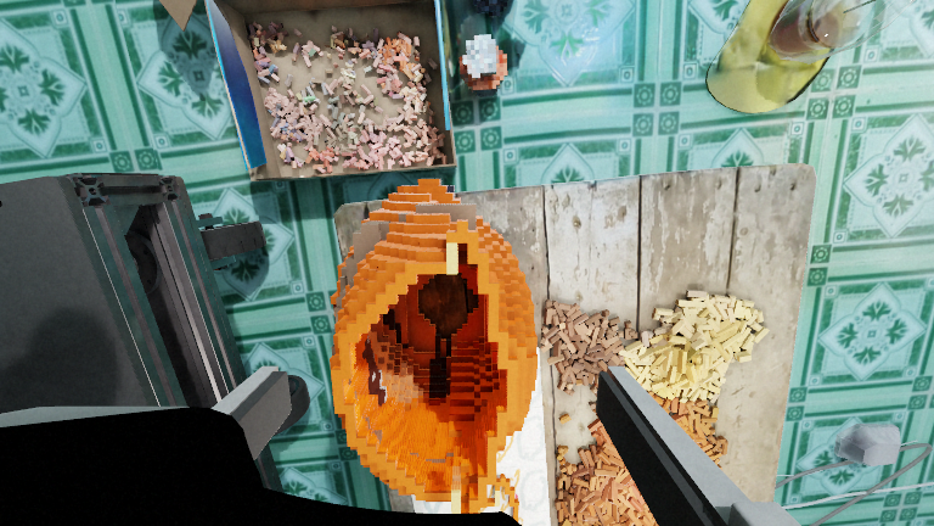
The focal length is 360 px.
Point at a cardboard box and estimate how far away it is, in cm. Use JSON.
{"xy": [246, 89], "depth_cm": 55.1}
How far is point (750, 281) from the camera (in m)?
0.400
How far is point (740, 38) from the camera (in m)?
0.609
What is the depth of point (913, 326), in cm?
74.8
